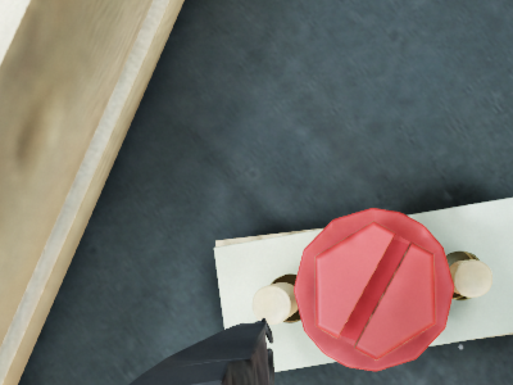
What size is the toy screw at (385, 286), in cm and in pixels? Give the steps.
Actual size ≈ 3.3 cm
Opposite edges: (298, 311), (449, 268)
Size in pixels = √((449 - 298)² + (311 - 268)²) = 157 px
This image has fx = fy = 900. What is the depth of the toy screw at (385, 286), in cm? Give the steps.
Distance from the camera = focal length × actual size / size in pixels = 900 × 3.3 / 157 = 18.9 cm
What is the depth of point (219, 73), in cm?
23.1
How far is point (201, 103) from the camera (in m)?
0.230
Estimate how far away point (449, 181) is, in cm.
22.9
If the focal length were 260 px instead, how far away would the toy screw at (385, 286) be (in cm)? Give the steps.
Distance from the camera = focal length × actual size / size in pixels = 260 × 3.3 / 157 = 5.5 cm
